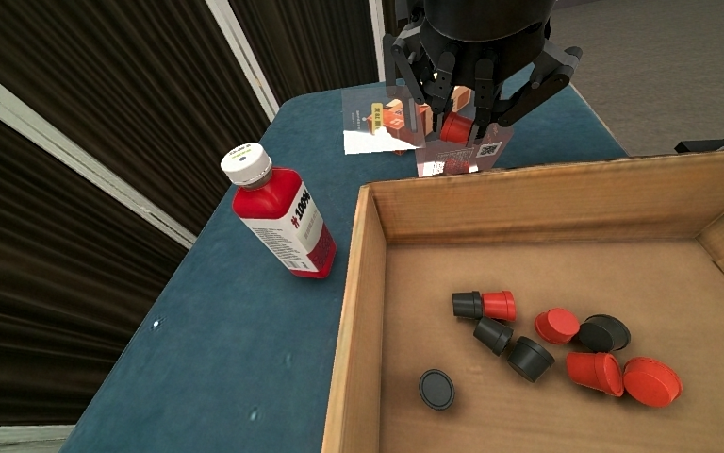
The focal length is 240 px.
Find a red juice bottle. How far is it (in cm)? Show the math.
Position in the image: (307, 253)
Edge pixels: (263, 242), (317, 209)
Apparent size = √((317 - 263)² + (242 - 209)²) = 63 px
Physical size ≈ 7.2 cm
Distance = focal length × physical size / apparent size = 240 × 7.2 / 63 = 27.4 cm
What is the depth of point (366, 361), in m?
0.200
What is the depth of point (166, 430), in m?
0.260
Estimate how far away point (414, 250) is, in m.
0.327
